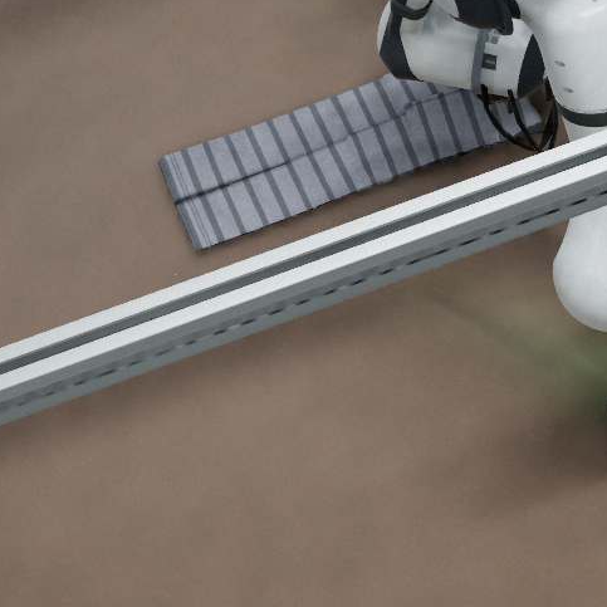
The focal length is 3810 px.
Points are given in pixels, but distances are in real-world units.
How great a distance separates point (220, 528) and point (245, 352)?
0.24 meters

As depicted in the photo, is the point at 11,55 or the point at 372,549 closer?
the point at 372,549

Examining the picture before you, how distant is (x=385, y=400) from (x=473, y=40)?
41.5 centimetres

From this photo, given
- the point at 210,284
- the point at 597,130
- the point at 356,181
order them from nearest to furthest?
1. the point at 210,284
2. the point at 597,130
3. the point at 356,181

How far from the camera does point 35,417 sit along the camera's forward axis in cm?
413.2

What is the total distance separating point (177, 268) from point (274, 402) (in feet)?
0.76

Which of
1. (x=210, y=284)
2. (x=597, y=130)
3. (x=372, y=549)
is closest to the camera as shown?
(x=210, y=284)

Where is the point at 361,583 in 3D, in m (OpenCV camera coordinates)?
(0.059, 0.288, 3.918)

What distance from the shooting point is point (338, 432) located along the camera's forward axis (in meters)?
4.05

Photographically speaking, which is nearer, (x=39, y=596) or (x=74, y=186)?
(x=39, y=596)

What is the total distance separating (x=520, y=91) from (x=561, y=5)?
0.43 metres

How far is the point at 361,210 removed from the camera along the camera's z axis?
4.25 m

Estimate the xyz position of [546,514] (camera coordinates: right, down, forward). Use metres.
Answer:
(0.250, 0.218, 3.936)

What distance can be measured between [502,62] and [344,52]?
527 mm

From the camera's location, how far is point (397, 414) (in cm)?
405.2

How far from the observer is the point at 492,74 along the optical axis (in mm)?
3913

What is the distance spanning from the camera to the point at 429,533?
3945mm

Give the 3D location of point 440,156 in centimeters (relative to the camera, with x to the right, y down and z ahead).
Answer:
(15.3, -16.5, 426.2)

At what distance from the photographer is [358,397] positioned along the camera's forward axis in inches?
160.45

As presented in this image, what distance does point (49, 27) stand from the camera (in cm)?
451.2

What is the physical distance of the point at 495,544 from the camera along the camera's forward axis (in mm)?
3922

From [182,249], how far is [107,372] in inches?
66.39

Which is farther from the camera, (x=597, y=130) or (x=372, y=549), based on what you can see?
(x=372, y=549)
